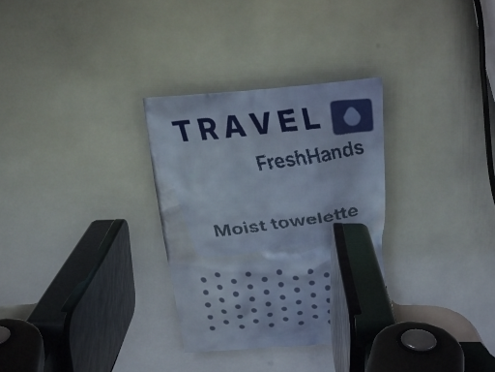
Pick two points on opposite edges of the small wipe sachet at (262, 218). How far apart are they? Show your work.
Real size: about 6.0 cm
Endpoints: (161, 227), (384, 208)
Apparent size = sqrt((384 - 161)^2 + (227 - 208)^2) = 224 px
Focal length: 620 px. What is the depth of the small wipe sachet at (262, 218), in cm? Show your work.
Distance from the camera = focal length * real size / apparent size = 620 * 6.0 / 224 = 16.6 cm
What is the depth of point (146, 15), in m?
0.15
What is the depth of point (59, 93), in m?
0.15
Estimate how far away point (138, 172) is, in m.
0.16
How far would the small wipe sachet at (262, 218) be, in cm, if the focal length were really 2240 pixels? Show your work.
Distance from the camera = focal length * real size / apparent size = 2240 * 6.0 / 224 = 60.0 cm
